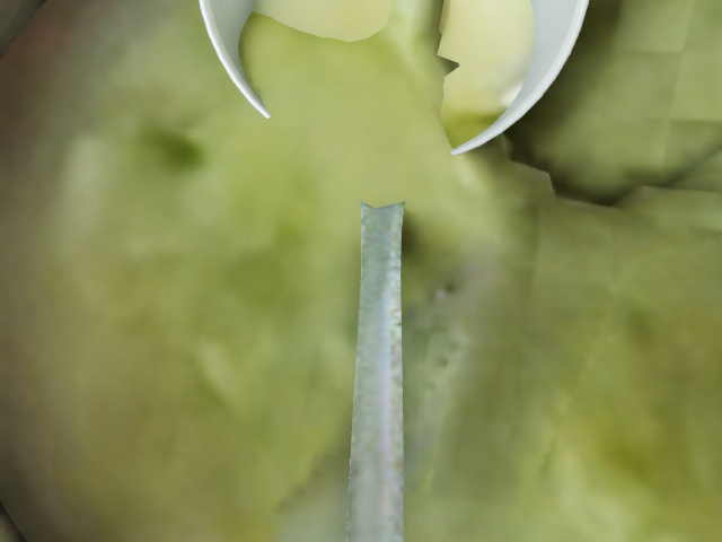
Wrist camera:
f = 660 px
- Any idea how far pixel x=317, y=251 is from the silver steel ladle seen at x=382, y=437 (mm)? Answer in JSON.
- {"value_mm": 47}
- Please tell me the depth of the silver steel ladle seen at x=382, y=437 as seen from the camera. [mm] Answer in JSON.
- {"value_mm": 113}
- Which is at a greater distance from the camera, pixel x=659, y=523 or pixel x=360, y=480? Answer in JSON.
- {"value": "pixel x=659, y=523"}
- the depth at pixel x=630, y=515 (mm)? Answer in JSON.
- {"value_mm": 137}
